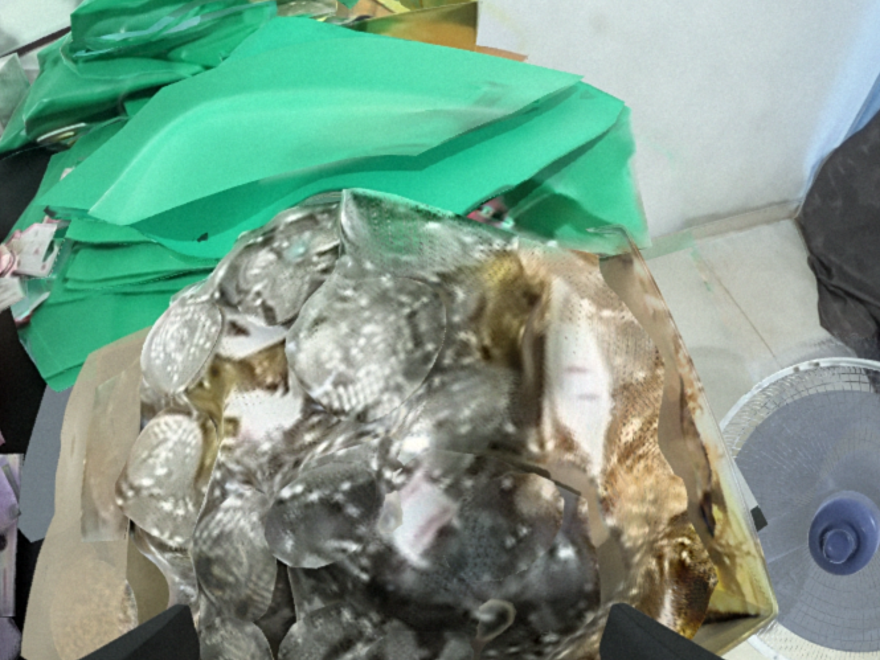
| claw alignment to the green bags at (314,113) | 36 millimetres left / 124 millimetres up |
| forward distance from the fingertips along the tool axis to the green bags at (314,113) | 153 millimetres |
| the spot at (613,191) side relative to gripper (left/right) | right |
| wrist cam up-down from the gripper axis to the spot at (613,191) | 95 millimetres up |
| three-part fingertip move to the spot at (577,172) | 89 millimetres right / 103 millimetres up / 191 millimetres forward |
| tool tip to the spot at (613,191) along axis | 185 millimetres |
